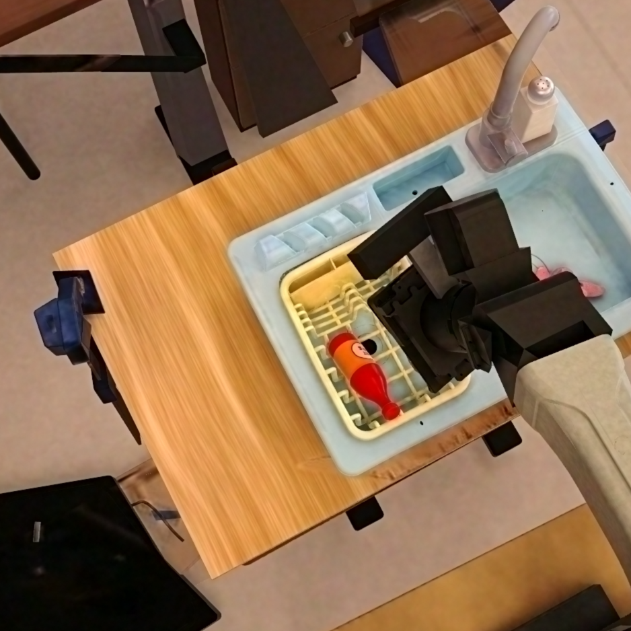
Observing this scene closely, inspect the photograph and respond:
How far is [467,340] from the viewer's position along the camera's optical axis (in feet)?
2.12

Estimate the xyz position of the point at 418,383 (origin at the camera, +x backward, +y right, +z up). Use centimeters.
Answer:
(-96.8, 10.5, -6.9)

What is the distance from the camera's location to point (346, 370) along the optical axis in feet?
3.04

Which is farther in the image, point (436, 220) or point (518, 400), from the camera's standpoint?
point (436, 220)

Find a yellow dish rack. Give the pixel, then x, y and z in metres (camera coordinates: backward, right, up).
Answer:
(316, 279), at (-0.938, 0.001, 0.036)

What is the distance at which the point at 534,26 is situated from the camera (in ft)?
2.75

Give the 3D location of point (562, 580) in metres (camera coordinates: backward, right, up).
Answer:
(-0.970, 0.252, -0.271)

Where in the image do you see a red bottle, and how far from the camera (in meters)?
[373,379], 0.906 meters

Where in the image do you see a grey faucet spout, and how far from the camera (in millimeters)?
[496,108], 905 millimeters

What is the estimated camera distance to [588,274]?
1001 millimetres

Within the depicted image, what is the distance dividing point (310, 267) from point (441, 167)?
195 mm

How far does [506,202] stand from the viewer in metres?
1.02

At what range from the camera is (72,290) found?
3.194ft

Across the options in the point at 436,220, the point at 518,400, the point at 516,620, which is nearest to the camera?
the point at 518,400

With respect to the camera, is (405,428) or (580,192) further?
(580,192)

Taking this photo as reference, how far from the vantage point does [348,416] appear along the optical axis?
0.90m

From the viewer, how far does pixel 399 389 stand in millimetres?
966

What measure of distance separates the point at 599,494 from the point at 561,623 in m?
0.43

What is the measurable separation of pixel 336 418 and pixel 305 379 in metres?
0.05

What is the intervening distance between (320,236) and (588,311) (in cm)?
37.9
